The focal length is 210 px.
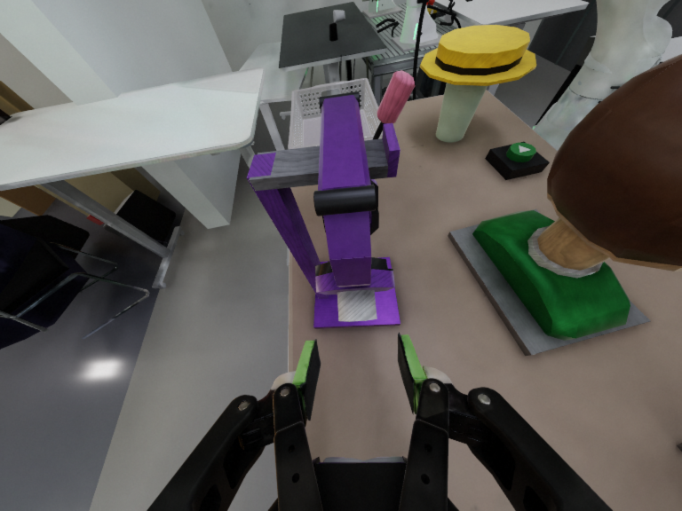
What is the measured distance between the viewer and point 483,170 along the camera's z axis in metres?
0.445

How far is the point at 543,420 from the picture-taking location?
23.4cm

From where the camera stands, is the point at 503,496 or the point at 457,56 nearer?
the point at 503,496

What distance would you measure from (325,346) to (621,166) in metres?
0.331

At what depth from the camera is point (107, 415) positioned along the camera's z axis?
3.516ft

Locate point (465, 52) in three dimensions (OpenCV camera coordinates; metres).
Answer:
(0.210, -0.341, 0.347)

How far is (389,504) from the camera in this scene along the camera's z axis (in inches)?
2.43

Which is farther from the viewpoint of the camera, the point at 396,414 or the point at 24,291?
the point at 24,291

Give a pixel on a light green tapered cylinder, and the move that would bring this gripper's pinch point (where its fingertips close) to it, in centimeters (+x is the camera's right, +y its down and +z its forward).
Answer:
[462,104], offset (24.0, -38.0, 28.0)

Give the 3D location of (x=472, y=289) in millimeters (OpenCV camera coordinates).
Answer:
(203, 53, 318)

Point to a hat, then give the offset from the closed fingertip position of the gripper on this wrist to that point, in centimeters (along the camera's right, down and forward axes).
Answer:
(474,60), offset (21.4, -39.5, 19.9)

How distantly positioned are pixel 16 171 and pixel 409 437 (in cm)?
130.5

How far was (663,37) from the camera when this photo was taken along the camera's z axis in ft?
1.284

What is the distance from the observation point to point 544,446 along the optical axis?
0.230 ft

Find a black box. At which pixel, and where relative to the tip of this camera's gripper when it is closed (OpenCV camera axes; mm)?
(528, 161), offset (361, -251, 260)

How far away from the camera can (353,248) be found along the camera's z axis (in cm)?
10.5

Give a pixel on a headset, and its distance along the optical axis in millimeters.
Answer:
(347,216), 99 millimeters

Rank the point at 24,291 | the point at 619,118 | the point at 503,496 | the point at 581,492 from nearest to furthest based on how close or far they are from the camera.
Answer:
1. the point at 581,492
2. the point at 619,118
3. the point at 503,496
4. the point at 24,291

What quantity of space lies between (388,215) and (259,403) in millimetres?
369

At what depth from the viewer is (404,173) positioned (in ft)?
1.534

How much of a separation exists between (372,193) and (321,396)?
277mm
